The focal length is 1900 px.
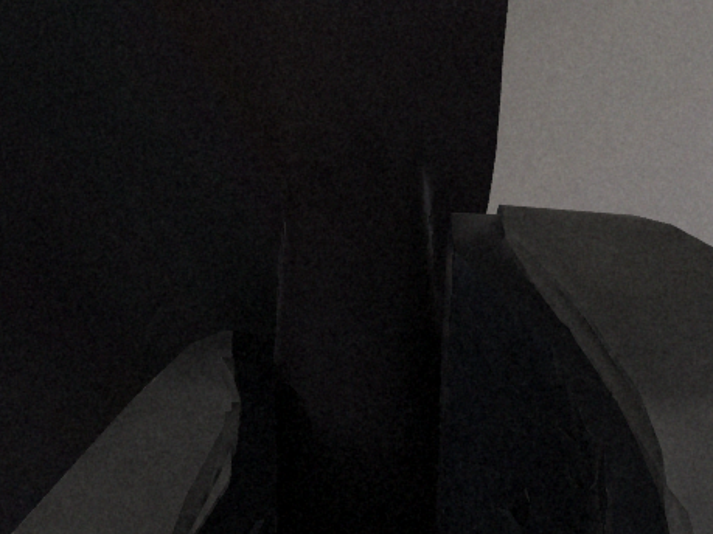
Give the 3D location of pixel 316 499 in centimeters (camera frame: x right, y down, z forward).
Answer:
(-0.2, 1.3, 10.8)

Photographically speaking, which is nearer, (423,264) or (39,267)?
(423,264)

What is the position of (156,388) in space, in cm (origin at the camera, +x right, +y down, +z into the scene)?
(-1.1, 0.7, 10.6)

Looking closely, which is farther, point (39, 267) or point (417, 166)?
point (39, 267)

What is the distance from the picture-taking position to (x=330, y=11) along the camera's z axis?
0.109m

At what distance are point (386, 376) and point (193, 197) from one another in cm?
2.7

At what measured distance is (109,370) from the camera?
15.6cm

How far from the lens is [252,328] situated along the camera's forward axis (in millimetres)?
125

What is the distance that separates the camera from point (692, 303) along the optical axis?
0.084m

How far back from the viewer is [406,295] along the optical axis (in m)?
0.107

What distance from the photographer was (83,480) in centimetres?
10.1

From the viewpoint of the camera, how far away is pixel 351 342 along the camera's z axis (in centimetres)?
10.5

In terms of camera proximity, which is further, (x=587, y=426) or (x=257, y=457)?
(x=257, y=457)

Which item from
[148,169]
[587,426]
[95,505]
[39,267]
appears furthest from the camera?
[39,267]

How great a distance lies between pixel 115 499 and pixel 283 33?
0.028 meters

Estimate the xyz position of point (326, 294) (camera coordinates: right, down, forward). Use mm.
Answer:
(-2, 2, 106)

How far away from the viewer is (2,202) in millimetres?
153

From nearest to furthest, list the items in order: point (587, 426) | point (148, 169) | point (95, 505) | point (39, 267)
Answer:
point (587, 426)
point (95, 505)
point (148, 169)
point (39, 267)

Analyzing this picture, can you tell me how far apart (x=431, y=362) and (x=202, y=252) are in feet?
0.085

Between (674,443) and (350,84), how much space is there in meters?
0.038

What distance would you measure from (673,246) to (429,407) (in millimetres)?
25

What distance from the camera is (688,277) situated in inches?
3.38
